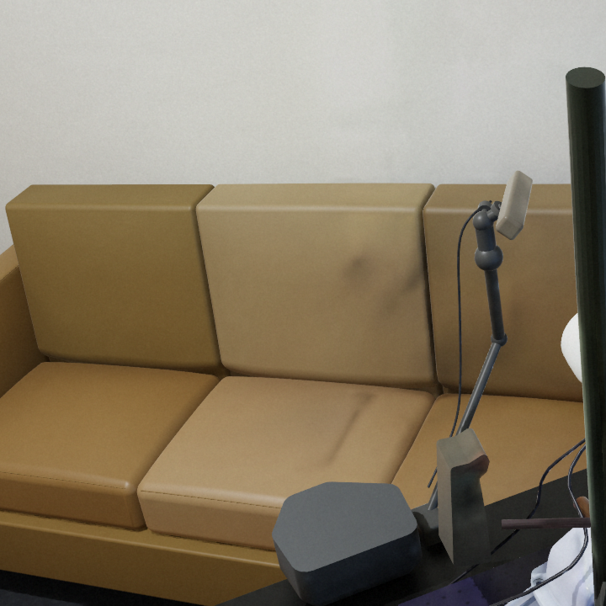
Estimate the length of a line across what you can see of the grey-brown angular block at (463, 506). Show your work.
True size ≈ 18.6 cm
Edges: (462, 431), (465, 565)
Size in pixels = √((465 - 462)² + (565 - 431)²) = 134 px
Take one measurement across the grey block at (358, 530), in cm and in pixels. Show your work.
True size ≈ 21.5 cm
Edges: (278, 561), (411, 511)
Size in pixels = √((411 - 278)² + (561 - 511)²) = 142 px
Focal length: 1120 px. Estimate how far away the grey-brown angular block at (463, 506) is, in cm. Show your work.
Depth = focal length × true size / size in pixels = 1120 × 18.6 / 134 = 155.5 cm
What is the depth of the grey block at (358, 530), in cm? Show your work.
Depth = focal length × true size / size in pixels = 1120 × 21.5 / 142 = 169.6 cm
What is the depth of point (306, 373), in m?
2.81
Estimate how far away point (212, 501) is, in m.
2.48
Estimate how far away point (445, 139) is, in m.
2.56
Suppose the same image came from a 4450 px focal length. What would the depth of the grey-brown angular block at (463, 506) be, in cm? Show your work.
Depth = focal length × true size / size in pixels = 4450 × 18.6 / 134 = 617.7 cm
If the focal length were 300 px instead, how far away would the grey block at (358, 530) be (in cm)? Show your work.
Depth = focal length × true size / size in pixels = 300 × 21.5 / 142 = 45.4 cm
